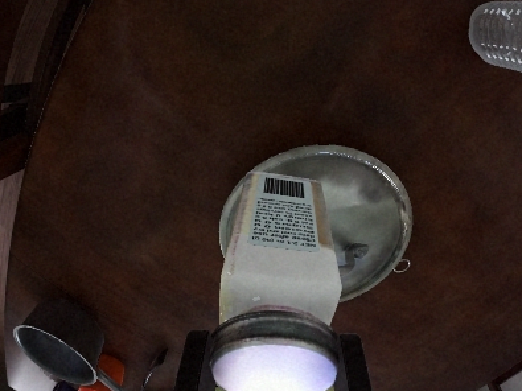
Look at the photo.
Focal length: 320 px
how much do we translate the arm in the plane perpendicular to the gripper's axis to target the water bottle at (520, 33)
(Unit: cm) Digits only. Use signs: + is right and up.

(17.5, 11.4)

how much do we translate the arm in the plane perpendicular to the gripper's axis to target the steel pot at (62, 326)
(Unit: cm) Digits only. Positive means right and up.

(-31.3, -24.1)

After a 30 cm push forward along its pointing axis, is the end effector still shy of the steel pot at (62, 326)? Reply YES or NO.

NO

How far in the gripper's pointing direction does the water bottle at (520, 33) lie beyond the fingertips? (Unit: cm) Digits only.

14.6

